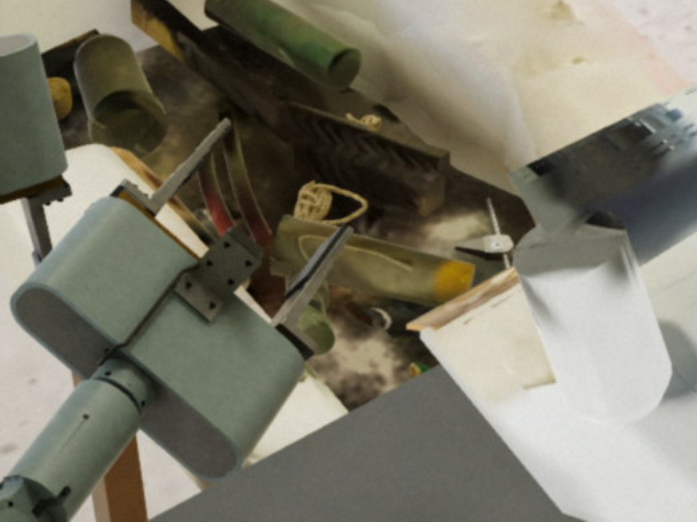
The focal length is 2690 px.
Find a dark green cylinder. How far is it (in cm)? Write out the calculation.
Location: (335, 70)
Edges: (270, 54), (294, 13)
Size in the image = sqrt((294 - 270)**2 + (54 - 13)**2) = 48 px
Real size ~ 3.5 cm
Distance = focal length * real size / size in the image = 2690 * 3.5 / 48 = 196.1 cm
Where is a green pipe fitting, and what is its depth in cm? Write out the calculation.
Location: (104, 70)
Edges: (86, 112), (148, 81)
Size in the image = sqrt((148 - 86)**2 + (112 - 81)**2) = 69 px
Real size ~ 5.0 cm
Distance = focal length * real size / size in the image = 2690 * 5.0 / 69 = 194.9 cm
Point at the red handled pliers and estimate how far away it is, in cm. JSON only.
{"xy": [237, 176], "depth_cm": 190.3}
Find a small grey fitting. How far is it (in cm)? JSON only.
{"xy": [505, 250], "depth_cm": 186.3}
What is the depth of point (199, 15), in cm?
204.2
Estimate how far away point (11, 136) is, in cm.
160.2
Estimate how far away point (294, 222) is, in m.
1.831
